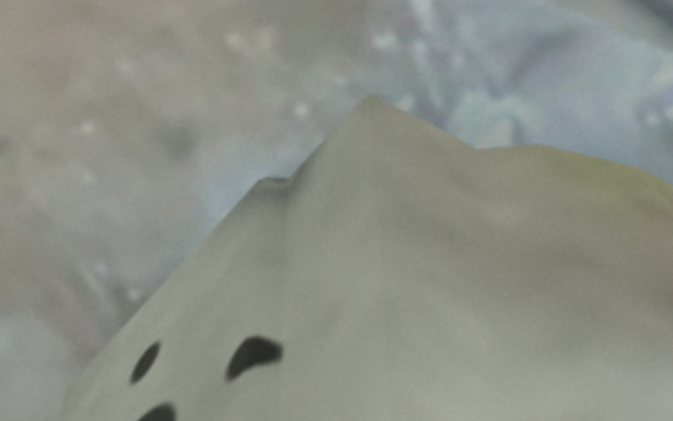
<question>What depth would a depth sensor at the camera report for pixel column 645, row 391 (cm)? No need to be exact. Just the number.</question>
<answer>15</answer>
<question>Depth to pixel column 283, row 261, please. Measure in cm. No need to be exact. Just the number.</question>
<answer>18</answer>
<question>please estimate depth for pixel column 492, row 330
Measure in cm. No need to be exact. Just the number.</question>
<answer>16</answer>
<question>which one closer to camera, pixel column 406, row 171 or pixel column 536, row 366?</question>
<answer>pixel column 536, row 366</answer>
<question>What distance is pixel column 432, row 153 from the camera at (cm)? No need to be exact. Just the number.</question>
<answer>19</answer>
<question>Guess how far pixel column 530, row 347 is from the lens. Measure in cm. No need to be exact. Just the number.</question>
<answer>16</answer>
